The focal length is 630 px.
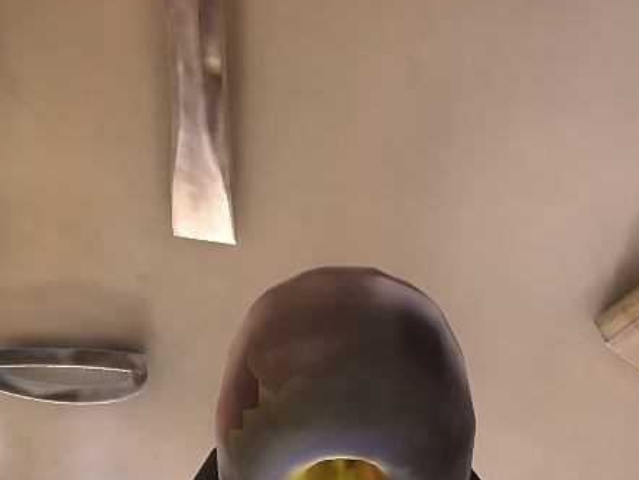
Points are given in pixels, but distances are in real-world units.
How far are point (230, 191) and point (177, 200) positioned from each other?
0.064 ft

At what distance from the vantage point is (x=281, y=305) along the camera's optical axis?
0.067 m

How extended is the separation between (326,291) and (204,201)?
0.504 ft

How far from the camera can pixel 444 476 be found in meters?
0.069

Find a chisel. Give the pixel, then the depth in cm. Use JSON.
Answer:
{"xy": [198, 87], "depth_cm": 18.2}

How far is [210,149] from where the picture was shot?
0.646 ft

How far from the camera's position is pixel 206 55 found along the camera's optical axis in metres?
0.177

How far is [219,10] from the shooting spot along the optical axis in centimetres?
17.2

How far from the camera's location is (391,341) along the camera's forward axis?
0.062 meters

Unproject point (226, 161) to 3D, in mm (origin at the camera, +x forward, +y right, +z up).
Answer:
(202, -30, 26)

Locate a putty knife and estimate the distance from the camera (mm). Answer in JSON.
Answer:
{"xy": [349, 418], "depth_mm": 61}

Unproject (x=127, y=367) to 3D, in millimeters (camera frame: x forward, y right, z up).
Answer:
(249, -76, -50)

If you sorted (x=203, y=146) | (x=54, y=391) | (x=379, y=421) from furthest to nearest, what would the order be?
(x=54, y=391), (x=203, y=146), (x=379, y=421)

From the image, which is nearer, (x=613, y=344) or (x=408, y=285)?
(x=408, y=285)

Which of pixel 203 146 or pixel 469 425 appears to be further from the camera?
pixel 203 146

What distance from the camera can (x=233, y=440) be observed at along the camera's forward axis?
6.8cm

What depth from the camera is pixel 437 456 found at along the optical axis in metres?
0.066
